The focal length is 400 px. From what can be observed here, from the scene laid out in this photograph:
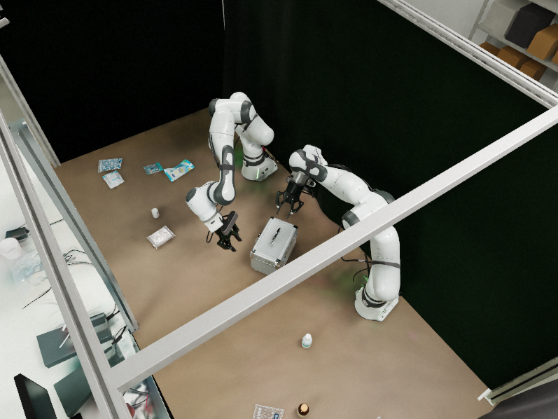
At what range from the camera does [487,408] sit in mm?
1700

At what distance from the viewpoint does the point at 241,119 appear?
184.8 cm

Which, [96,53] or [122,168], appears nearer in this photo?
[96,53]

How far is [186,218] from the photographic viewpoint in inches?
88.34

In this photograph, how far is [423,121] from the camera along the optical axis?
1454 millimetres

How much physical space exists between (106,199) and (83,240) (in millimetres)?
1105

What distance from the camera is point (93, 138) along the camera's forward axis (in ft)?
8.109

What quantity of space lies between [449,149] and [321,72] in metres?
0.722

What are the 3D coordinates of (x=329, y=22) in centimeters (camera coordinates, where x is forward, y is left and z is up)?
(167.0, -20.8, 76.9)

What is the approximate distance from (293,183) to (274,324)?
2.185ft

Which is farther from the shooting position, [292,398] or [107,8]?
[107,8]

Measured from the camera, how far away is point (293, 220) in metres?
2.267

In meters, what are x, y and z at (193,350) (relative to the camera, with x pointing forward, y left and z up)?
(1.800, 0.381, -0.630)

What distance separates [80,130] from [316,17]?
152.6cm

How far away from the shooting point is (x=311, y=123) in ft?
6.851

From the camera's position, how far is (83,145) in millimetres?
2461

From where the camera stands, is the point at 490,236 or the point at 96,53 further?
the point at 96,53
